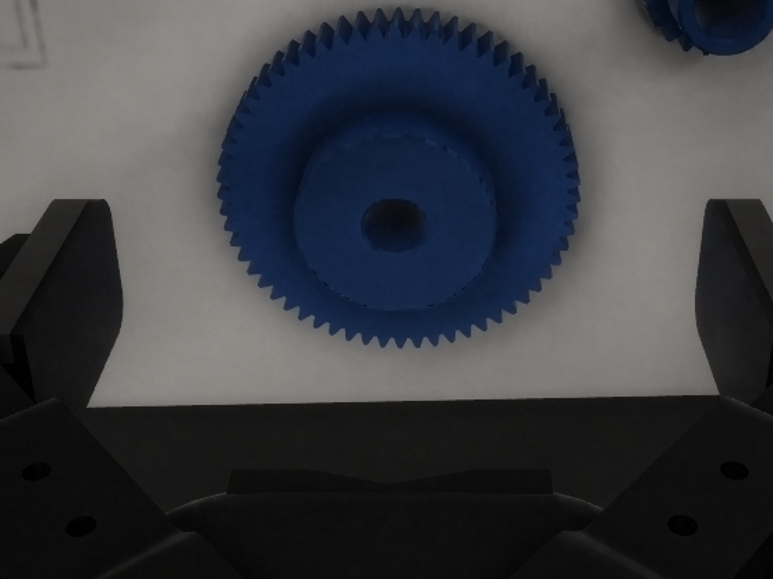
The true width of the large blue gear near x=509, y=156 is 6.2 centimetres.
